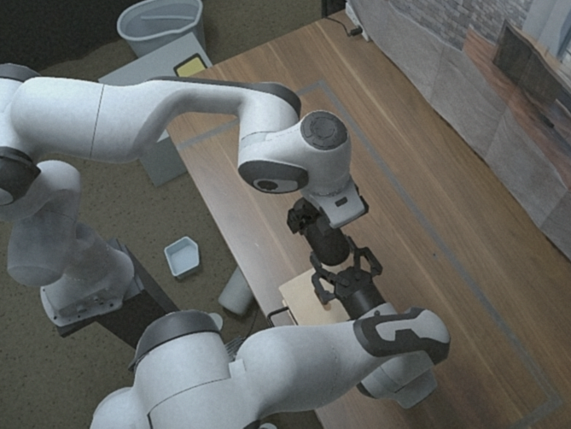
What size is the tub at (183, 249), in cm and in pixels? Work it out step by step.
Real span ≈ 14.6 cm
Edges: (176, 241), (191, 274)
Apparent span = √((191 - 176)² + (274 - 241)²) = 36 px
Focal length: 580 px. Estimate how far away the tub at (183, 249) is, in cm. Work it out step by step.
Distance = focal length · real span / apparent span = 580 · 14.6 / 36 = 235.2 cm
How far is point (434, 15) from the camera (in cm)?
140.8
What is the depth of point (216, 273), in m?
2.37
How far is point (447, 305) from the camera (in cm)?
141.4
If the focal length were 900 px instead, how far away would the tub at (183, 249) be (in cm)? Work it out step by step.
Distance = focal length · real span / apparent span = 900 · 14.6 / 36 = 365.0 cm
